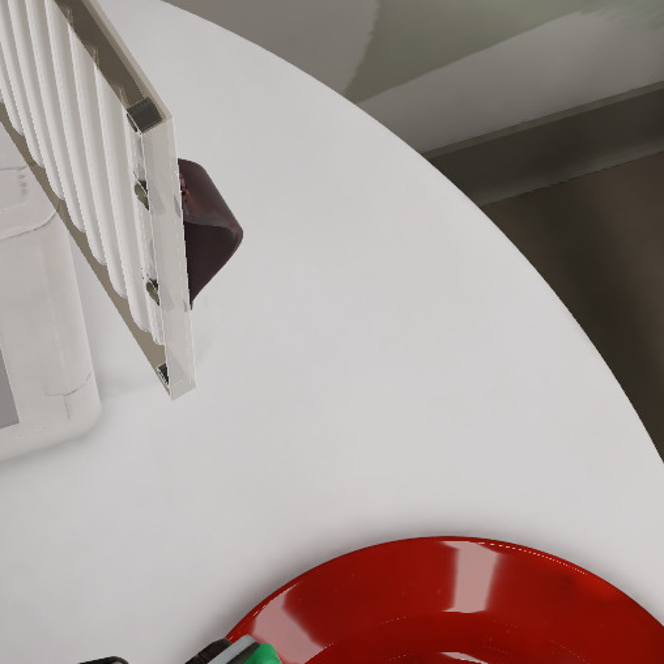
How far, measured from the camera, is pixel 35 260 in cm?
131.0

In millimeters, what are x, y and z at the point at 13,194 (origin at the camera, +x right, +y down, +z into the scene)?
(-120, -52, 1238)

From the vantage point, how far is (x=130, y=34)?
5.243 feet

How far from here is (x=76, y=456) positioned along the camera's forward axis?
60.16 inches

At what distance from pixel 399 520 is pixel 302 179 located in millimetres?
175

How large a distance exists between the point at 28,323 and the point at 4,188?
151 mm

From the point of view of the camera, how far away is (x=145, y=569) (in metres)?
1.511

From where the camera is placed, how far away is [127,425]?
1533 millimetres

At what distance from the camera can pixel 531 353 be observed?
5.078ft

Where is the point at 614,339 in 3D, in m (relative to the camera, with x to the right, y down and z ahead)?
(0.200, 0.005, 2.339)

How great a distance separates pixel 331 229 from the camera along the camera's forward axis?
1.567 m

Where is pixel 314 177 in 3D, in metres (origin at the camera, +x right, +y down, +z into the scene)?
(-0.008, -0.074, 1.575)

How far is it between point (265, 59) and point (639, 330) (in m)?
0.798

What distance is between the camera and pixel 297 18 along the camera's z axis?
6.562 feet

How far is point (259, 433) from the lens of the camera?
5.030 feet
